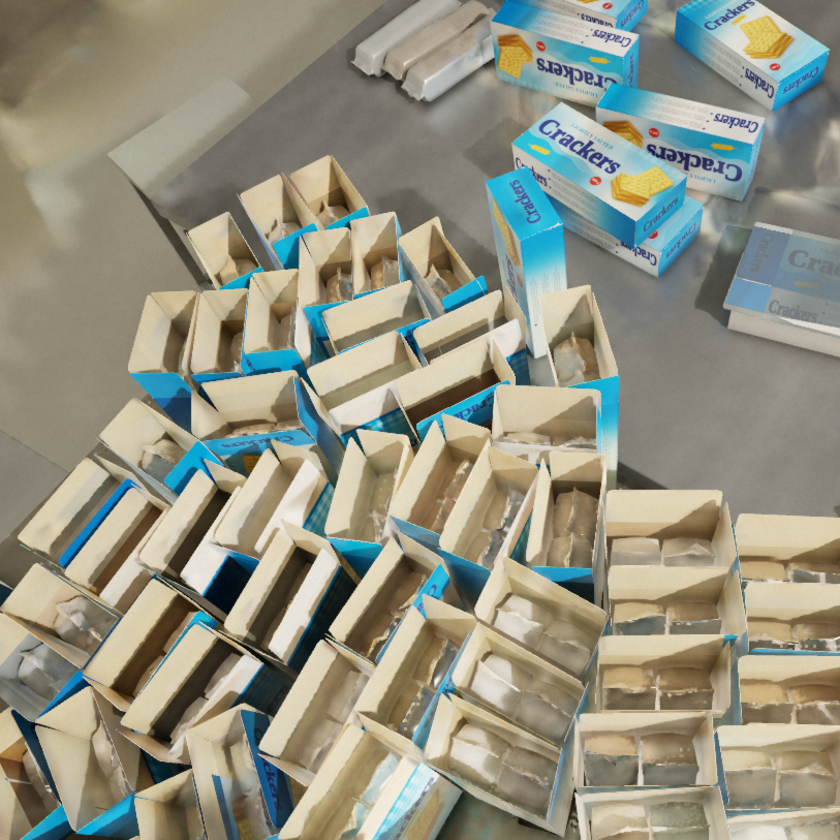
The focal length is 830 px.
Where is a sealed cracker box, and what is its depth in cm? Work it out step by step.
Position in the image: (730, 36)
Edges: (686, 4), (811, 87)
Size in the image = √((811 - 686)² + (87 - 4)²) = 150 px
Physical size ≈ 26.1 cm
Distance from the camera = focal length · physical size / size in the image = 830 · 26.1 / 150 = 144.4 cm
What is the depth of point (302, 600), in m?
0.783
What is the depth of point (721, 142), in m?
1.219
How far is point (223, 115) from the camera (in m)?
1.849
